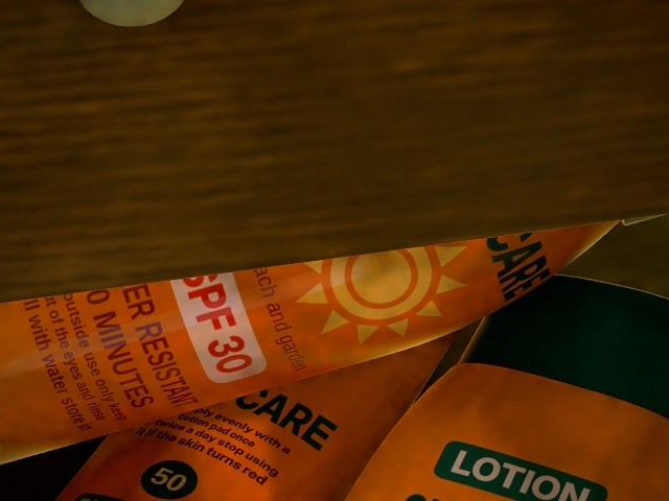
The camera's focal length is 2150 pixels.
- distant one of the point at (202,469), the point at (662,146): The point at (202,469)
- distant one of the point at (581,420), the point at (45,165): The point at (581,420)
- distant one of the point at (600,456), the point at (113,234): The point at (600,456)
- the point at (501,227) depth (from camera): 26 cm
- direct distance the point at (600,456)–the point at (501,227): 15 cm
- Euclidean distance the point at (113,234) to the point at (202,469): 17 cm
